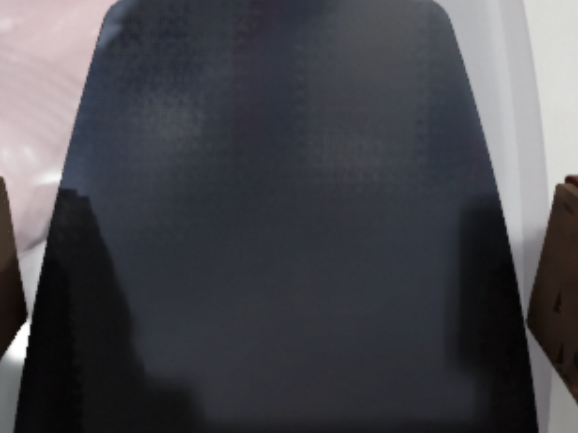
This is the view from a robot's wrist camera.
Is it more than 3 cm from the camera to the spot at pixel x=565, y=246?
yes
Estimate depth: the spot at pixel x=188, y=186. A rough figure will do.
8 cm
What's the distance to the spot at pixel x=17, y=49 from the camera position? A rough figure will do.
18 cm
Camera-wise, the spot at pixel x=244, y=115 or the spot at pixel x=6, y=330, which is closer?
the spot at pixel x=6, y=330
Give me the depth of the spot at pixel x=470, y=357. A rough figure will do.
7 cm
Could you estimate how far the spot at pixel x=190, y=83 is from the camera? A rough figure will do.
9 cm
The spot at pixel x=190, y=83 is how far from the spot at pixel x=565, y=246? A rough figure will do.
7 cm
